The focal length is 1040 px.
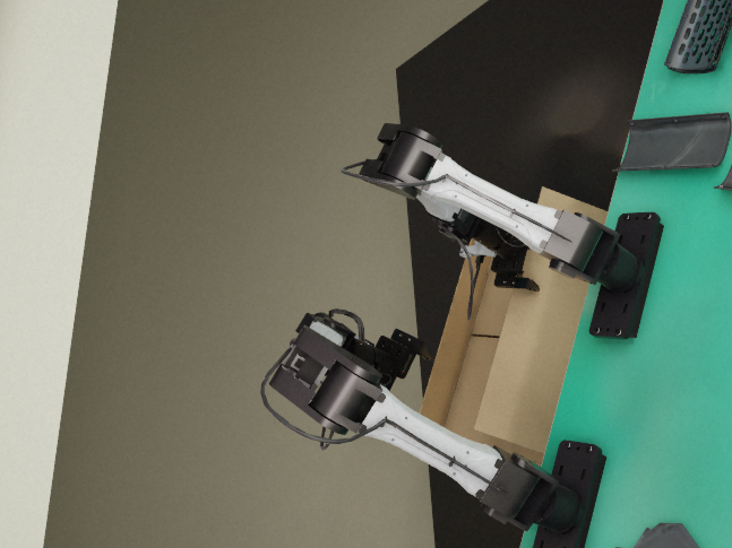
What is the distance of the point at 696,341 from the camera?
1.437 meters

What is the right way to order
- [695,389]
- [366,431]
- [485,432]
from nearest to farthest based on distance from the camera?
[366,431] → [695,389] → [485,432]

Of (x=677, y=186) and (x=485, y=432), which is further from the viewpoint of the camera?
(x=485, y=432)

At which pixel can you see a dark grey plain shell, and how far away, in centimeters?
(690,138), 157.7 centimeters

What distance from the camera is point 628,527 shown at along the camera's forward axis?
1402 mm

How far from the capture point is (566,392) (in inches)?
61.73

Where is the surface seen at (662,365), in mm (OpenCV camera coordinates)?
(420, 130, 1462)

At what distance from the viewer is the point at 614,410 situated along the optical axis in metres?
1.491

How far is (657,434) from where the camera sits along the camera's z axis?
142.4 cm

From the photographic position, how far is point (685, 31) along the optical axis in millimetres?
1648

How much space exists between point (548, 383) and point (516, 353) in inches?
3.18

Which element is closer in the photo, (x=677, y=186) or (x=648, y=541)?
(x=648, y=541)

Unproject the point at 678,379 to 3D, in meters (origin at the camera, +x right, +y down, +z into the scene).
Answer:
(0.435, 0.146, 1.435)

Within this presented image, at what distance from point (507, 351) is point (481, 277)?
40.9 cm

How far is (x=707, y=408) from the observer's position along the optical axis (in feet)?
4.542

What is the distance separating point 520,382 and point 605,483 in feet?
1.409

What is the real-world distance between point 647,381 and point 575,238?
0.228 meters

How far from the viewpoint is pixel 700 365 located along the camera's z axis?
4.650ft
